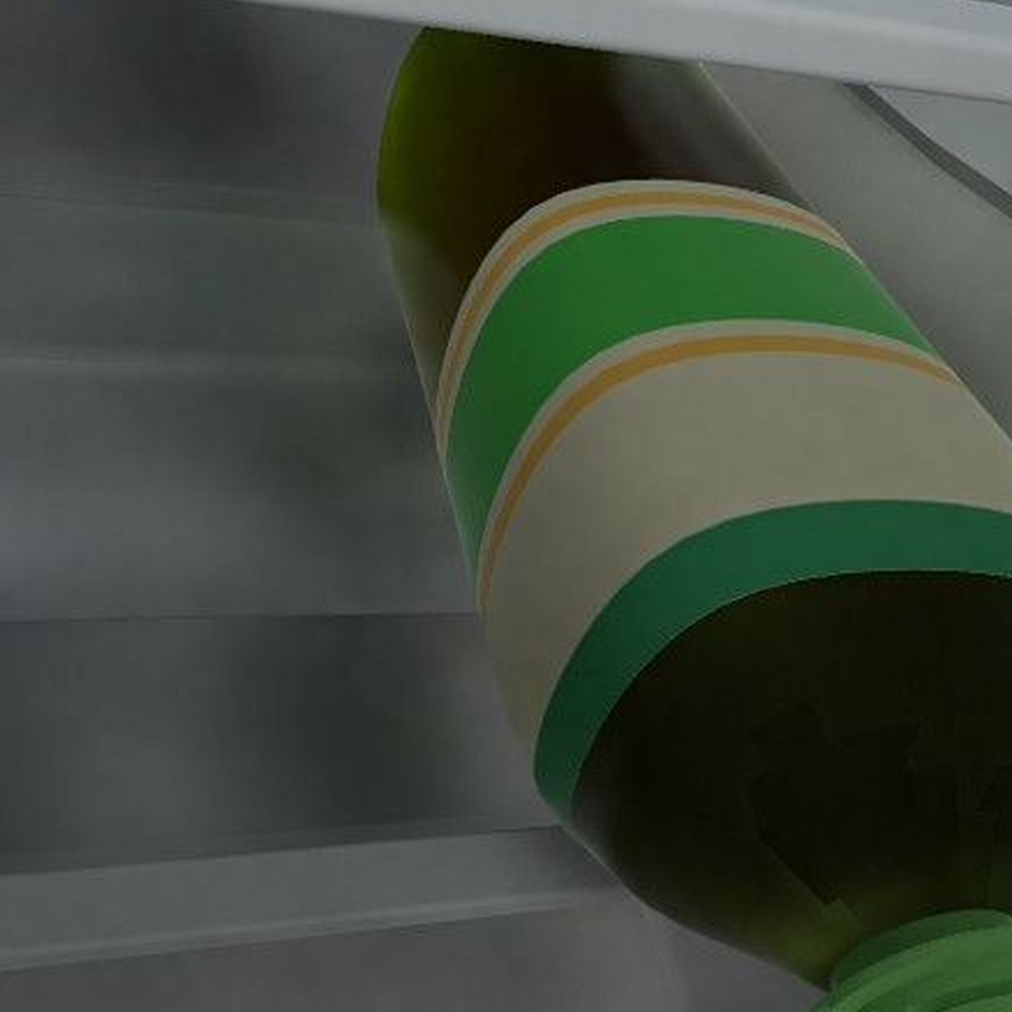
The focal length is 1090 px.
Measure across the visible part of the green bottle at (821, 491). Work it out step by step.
Actual size ≈ 10.3 cm
Endpoints: (471, 581), (1011, 443)
Size in pixels = √((1011 - 471)² + (581 - 443)²) = 557 px
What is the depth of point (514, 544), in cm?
20.8
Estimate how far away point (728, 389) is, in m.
0.18
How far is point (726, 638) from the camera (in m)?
0.16
